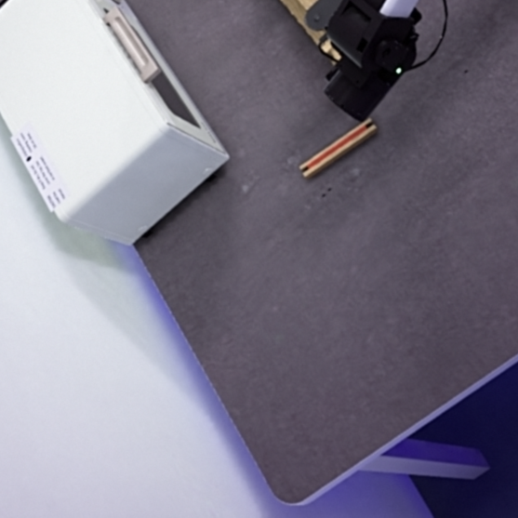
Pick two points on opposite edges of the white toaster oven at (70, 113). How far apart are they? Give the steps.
Real span ≈ 26.0 cm
Edge pixels: (16, 148), (162, 57)
Apparent span = √((162 − 16)² + (148 − 57)²) = 172 px
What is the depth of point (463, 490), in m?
2.166
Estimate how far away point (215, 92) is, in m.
1.744
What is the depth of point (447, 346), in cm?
146.9
